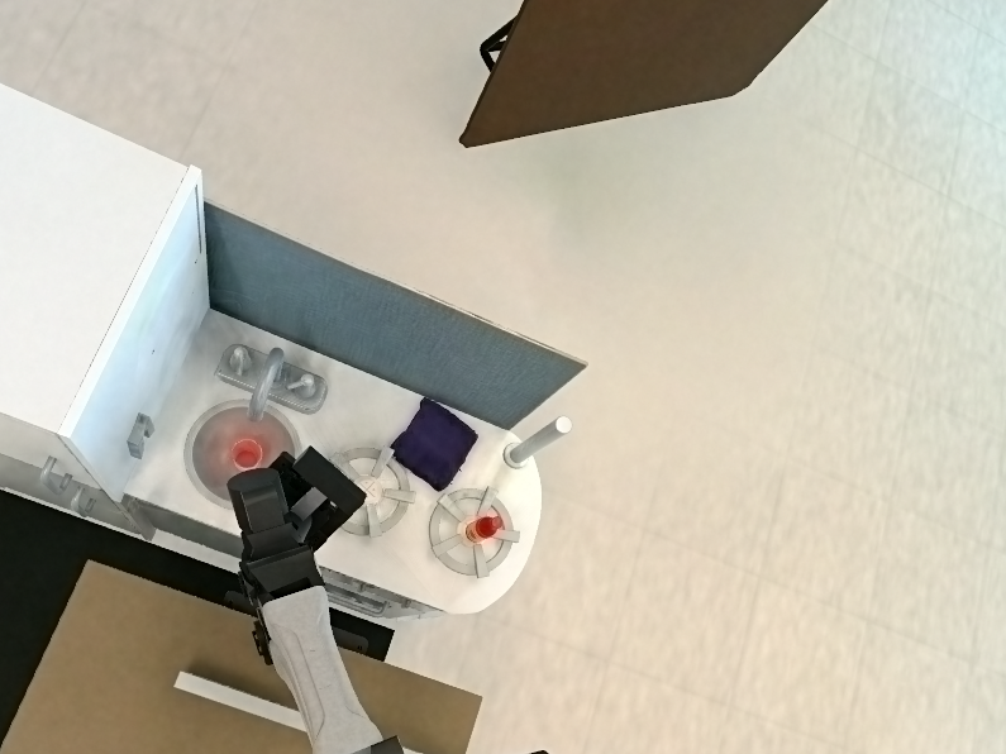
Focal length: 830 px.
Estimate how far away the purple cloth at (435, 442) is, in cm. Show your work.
True size ≈ 11.3 cm
Edges: (414, 474), (455, 415)
Apparent size = sqrt((455 - 414)^2 + (474 - 415)^2) = 72 px
Depth = focal length * true size / apparent size = 830 * 11.3 / 72 = 130.3 cm
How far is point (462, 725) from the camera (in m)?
1.109
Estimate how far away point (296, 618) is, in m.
0.840
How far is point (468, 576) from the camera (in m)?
1.250
